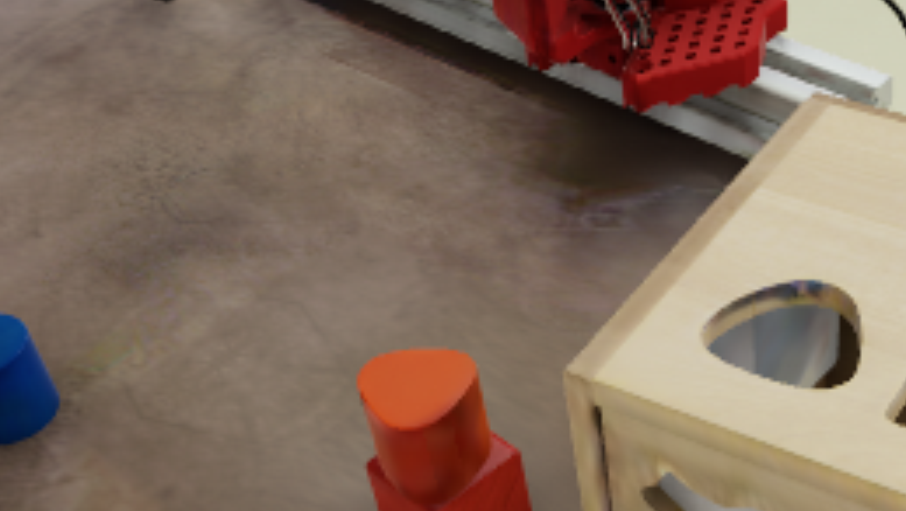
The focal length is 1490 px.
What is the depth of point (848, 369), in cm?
50.5
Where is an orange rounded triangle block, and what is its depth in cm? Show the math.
Pixel: (428, 467)
Edge pixels: (410, 350), (448, 500)
Apparent span = √((448 - 410)² + (500 - 350)²) = 155 px
Physical span ≈ 4.9 cm
Depth = focal length × physical span / apparent span = 1490 × 4.9 / 155 = 47.1 cm
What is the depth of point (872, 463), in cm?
33.5
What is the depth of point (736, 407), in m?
0.350
